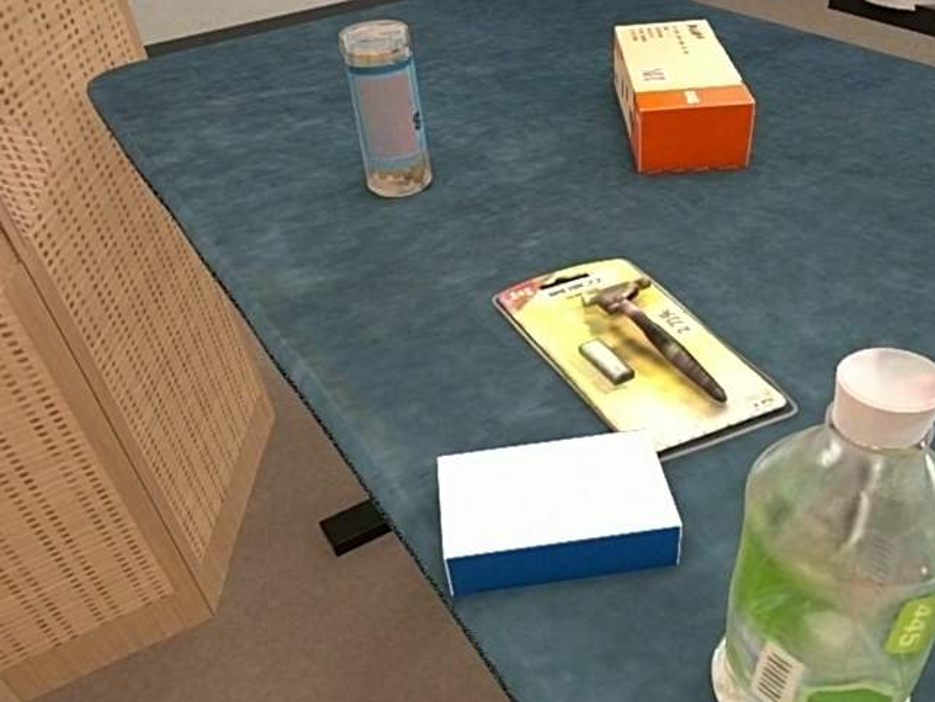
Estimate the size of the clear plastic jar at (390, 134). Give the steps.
Physical span ≈ 10.3 cm
Endpoints: (378, 57), (401, 196)
Span in the image = √((401 − 378)² + (196 − 57)²) = 141 px
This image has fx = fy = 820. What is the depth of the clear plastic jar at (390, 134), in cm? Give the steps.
Depth = focal length × physical span / span in the image = 820 × 10.3 / 141 = 59.9 cm
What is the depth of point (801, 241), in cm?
56.7
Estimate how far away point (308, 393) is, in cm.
48.4
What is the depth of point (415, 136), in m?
0.642
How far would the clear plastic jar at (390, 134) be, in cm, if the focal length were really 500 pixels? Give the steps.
Depth = focal length × physical span / span in the image = 500 × 10.3 / 141 = 36.5 cm
